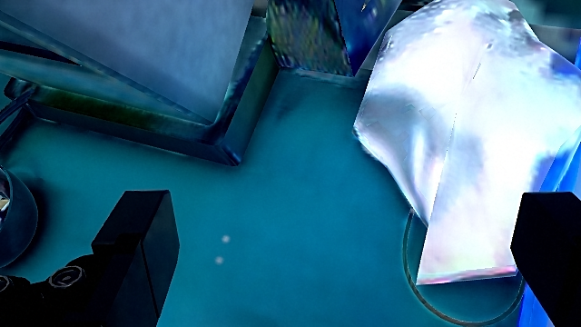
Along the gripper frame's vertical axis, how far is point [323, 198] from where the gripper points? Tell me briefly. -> It's 6.7 cm down.
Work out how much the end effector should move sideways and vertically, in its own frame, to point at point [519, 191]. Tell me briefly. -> Move 7.4 cm right and 3.5 cm down.
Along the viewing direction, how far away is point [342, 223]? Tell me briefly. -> Depth: 22.4 cm.
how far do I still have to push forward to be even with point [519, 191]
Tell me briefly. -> 6.9 cm or so.
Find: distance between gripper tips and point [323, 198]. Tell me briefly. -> About 13.4 cm straight-line.
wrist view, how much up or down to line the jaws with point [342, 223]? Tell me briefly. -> It's 7.4 cm down.
